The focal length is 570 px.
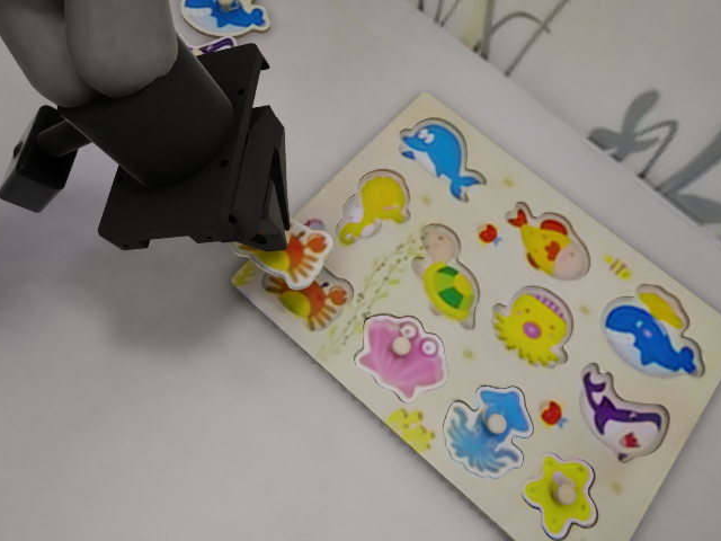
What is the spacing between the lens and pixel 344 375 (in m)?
0.367

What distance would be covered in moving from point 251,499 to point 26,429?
143 millimetres

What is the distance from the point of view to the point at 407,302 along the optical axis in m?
0.391

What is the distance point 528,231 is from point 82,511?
1.146 ft

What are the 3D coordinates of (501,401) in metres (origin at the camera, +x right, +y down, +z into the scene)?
(0.092, 0.086, 0.373)

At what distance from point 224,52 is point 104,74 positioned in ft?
0.290

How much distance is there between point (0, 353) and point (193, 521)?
162mm

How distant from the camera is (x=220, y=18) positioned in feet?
1.521

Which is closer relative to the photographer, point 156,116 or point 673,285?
point 156,116

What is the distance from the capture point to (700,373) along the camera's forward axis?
400mm

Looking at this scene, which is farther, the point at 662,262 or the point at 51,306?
the point at 662,262

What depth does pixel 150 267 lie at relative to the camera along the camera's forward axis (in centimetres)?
38.4

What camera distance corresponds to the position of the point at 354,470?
0.353 m

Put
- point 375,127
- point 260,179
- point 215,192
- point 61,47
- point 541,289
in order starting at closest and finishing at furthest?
point 61,47 → point 215,192 → point 260,179 → point 541,289 → point 375,127

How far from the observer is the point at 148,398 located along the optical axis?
1.159ft

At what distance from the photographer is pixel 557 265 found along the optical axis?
420mm

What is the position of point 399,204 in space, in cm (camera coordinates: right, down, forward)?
(2.9, -4.9, 42.2)
